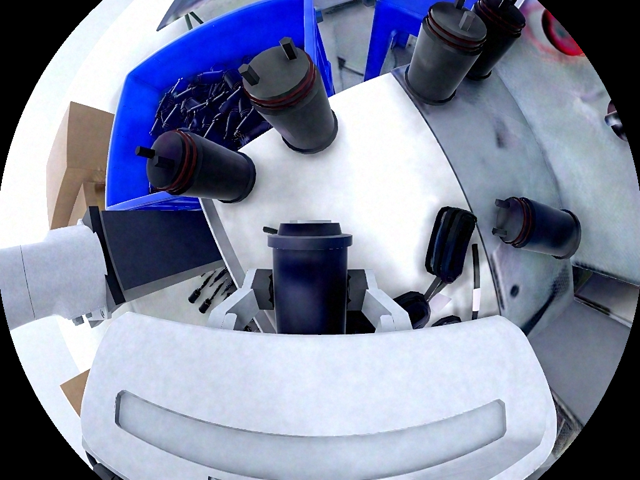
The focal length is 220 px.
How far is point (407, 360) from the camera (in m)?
0.066
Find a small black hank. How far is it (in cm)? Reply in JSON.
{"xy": [460, 224], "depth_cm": 13.0}
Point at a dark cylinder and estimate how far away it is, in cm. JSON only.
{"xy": [315, 275], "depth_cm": 10.2}
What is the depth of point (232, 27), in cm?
33.3
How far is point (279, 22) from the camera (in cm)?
34.5
